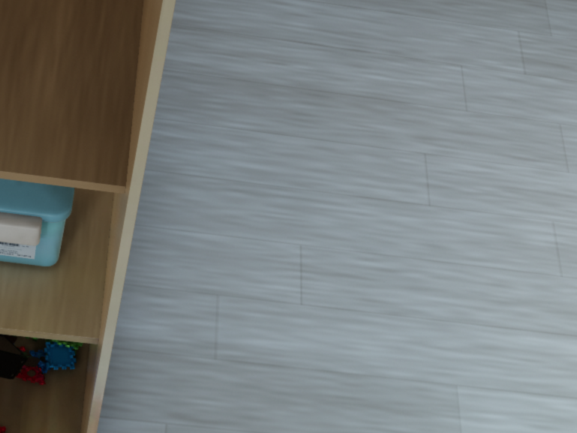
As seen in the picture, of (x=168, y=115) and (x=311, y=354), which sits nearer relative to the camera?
(x=311, y=354)

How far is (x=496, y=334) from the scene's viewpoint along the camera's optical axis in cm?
393.1

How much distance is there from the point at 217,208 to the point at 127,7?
5.946 ft

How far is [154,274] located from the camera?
385.6cm

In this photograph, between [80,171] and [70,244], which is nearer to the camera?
[80,171]

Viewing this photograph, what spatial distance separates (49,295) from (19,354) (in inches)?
9.17

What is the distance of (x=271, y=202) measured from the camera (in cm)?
409.5

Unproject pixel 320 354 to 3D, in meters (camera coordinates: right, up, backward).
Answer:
(0.077, -0.339, -3.782)

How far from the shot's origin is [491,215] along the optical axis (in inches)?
165.95

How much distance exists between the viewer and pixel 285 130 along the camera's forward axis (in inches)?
168.86

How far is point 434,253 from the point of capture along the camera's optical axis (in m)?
4.081

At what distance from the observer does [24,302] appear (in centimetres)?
229.2

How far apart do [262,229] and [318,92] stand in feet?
1.892

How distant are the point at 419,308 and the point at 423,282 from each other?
0.294 ft

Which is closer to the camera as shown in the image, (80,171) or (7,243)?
(80,171)

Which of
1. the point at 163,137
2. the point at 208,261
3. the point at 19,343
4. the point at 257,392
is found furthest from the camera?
the point at 163,137

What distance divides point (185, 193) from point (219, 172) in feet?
0.423

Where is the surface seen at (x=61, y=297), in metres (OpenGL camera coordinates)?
(-0.341, -0.121, -2.312)

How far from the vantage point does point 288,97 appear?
4.384m

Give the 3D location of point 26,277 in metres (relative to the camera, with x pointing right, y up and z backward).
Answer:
(-0.395, -0.092, -2.326)

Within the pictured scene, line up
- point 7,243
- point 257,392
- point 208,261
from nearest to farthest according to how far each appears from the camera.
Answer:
1. point 7,243
2. point 257,392
3. point 208,261

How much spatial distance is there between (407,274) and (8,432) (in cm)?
166.7

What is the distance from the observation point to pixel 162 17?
1.705 meters
